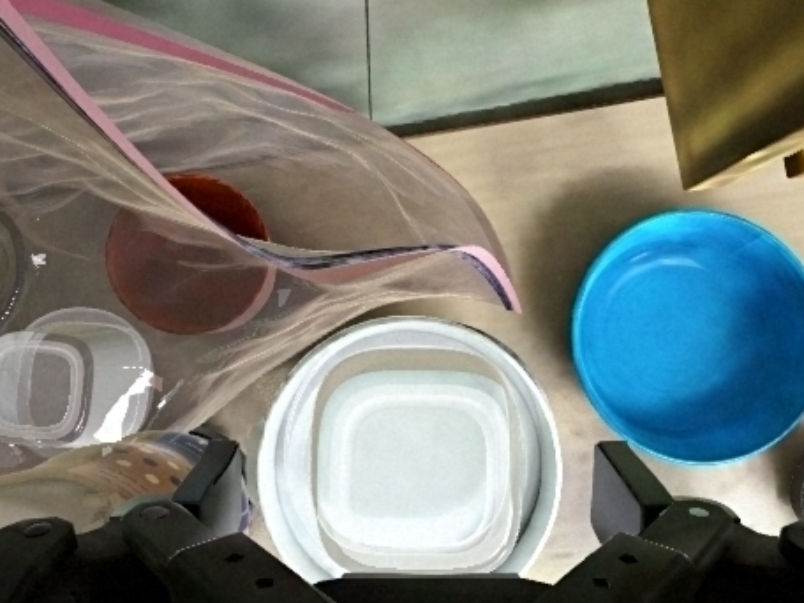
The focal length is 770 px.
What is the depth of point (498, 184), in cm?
39.8
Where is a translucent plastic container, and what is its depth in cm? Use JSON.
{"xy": [388, 473], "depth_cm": 17.8}
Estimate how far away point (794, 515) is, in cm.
38.4
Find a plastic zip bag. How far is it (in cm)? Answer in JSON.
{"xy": [36, 163], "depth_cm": 24.7}
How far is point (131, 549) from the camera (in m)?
0.14
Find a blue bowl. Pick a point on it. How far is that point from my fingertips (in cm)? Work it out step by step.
Where the fingertips would meet: at (416, 457), depth ≈ 19.9 cm
Blue bowl: at (714, 305), depth ≈ 38.8 cm
Ahead = object depth - fingertip depth = 38.8 - 19.9 = 18.9 cm
Right of the fingertips ≈ 15.7 cm
Down from the fingertips ≈ -3.5 cm
Distance = √(ahead² + right² + down²) = √(18.9² + 15.7² + (-3.5)²) = 24.8 cm
